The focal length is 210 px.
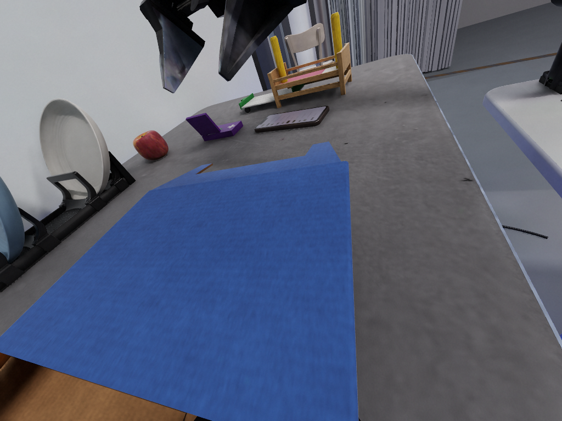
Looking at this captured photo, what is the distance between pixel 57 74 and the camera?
0.504m

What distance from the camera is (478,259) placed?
0.487 ft

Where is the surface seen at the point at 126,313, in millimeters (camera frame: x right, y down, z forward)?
(-88, 58, 120)

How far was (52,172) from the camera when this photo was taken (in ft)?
1.513

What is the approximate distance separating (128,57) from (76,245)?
0.621m

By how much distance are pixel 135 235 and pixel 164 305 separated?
0.091m

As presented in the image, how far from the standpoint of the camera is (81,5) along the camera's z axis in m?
0.545

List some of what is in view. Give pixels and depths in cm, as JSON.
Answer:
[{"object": "handheld game console", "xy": [228, 130], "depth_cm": 50.3}, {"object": "phone", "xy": [312, 120], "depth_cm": 40.6}, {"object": "off-white plate", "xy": [72, 134], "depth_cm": 43.8}, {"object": "red apple", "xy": [152, 149], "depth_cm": 51.8}, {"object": "bed", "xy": [314, 74], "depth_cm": 52.9}, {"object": "black plate rack", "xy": [74, 216], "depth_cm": 37.9}]

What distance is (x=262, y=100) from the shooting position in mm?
606

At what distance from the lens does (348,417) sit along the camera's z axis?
0.213 ft

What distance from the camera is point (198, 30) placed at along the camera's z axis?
90.3 cm

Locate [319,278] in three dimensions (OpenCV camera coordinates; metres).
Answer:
(0.018, 0.032, 0.101)

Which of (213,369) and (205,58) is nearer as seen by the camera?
(213,369)

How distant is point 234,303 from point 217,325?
1.2 centimetres

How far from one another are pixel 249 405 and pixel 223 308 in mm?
40

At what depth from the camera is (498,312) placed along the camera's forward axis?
124mm

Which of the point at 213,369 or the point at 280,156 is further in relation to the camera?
the point at 280,156

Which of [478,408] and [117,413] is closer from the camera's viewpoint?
[478,408]
